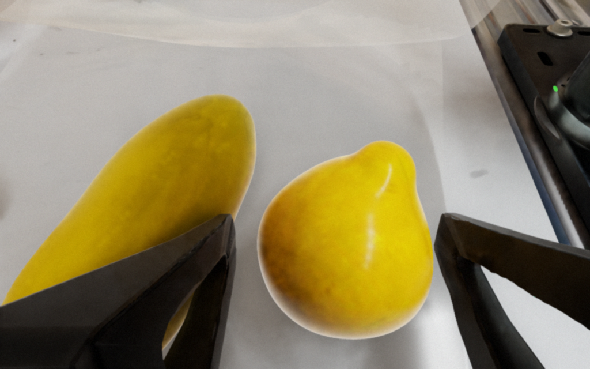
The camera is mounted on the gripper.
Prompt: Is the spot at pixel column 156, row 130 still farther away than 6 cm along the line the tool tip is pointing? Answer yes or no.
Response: No

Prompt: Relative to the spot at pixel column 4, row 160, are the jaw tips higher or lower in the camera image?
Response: The jaw tips are lower in the camera image.

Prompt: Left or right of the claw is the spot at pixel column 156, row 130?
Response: Aligning the TCP with the spot at pixel column 156, row 130 requires a shift to the left.

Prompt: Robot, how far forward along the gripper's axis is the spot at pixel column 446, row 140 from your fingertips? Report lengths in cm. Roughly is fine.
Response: In the gripper's forward direction, the gap from the tips to the spot at pixel column 446, row 140 measures 7 cm.

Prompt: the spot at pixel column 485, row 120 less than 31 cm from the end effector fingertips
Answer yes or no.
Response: Yes

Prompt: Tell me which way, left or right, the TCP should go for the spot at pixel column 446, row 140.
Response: In this image, the spot at pixel column 446, row 140 sits on the gripper's right.

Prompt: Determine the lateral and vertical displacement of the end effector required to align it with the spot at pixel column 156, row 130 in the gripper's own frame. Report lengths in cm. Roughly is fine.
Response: The in-plane displacement from the gripper axis to the spot at pixel column 156, row 130 amounts to 7 cm to the left and 3 cm up.

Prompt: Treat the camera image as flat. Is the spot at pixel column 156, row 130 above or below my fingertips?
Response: In the camera image, the spot at pixel column 156, row 130 is above the fingertips.

